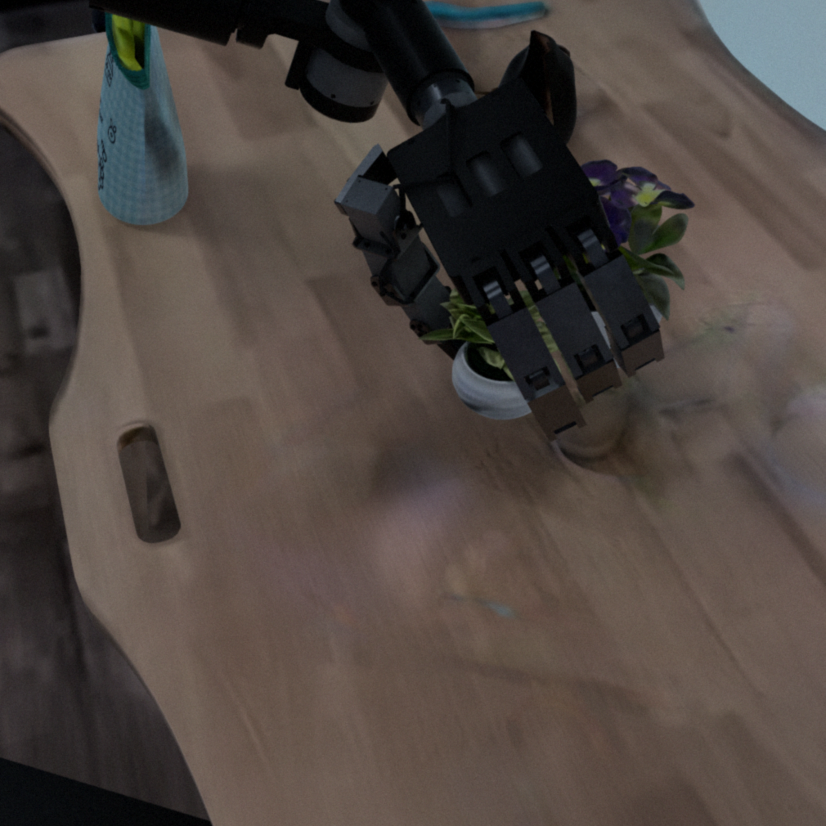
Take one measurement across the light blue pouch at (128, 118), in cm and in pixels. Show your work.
Actual span ~ 7.3 cm
Opposite edges: (98, 119), (178, 117)
Span in pixels = sqrt((178 - 98)**2 + (119 - 117)**2) = 80 px
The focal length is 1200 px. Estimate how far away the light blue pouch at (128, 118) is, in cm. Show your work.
Distance = focal length * actual span / span in pixels = 1200 * 7.3 / 80 = 109.5 cm
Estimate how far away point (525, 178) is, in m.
0.741
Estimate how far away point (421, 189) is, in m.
0.772
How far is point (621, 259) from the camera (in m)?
0.701
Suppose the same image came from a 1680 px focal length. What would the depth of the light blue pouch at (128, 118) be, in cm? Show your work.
Distance = focal length * actual span / span in pixels = 1680 * 7.3 / 80 = 153.3 cm
